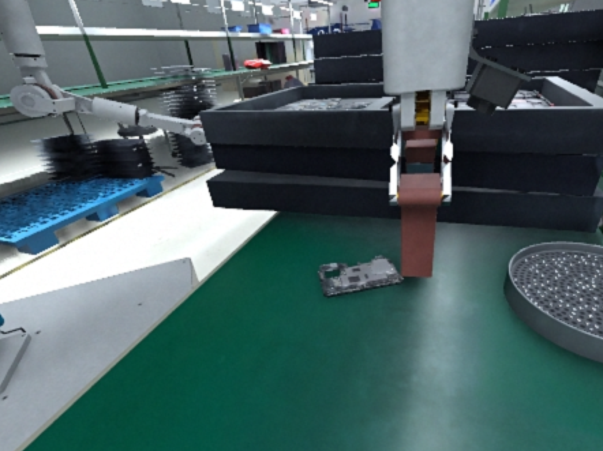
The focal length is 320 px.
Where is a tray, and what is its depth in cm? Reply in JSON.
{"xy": [527, 166], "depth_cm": 31.0}
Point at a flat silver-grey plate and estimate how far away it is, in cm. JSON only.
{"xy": [351, 278], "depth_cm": 27.6}
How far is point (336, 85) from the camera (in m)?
0.59
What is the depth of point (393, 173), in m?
0.17
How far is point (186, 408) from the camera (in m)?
0.19
